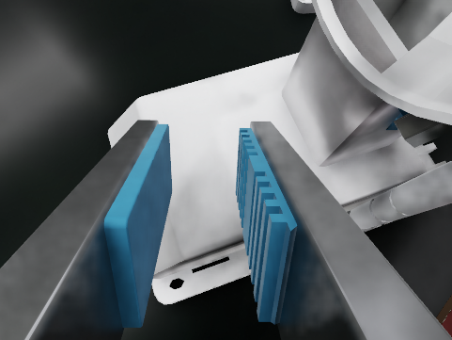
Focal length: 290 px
The alignment correction needed for the spot at pixel (27, 51) in the tool frame is 0.110 m left and 0.023 m up.
I need to move sideways to line up with the spot at pixel (61, 133), and the move is 0.081 m left.
The gap from the gripper tips to the spot at pixel (166, 288) is around 0.072 m.
The spot at pixel (27, 51) lies ahead of the gripper tips, along the gripper axis, by 0.119 m.
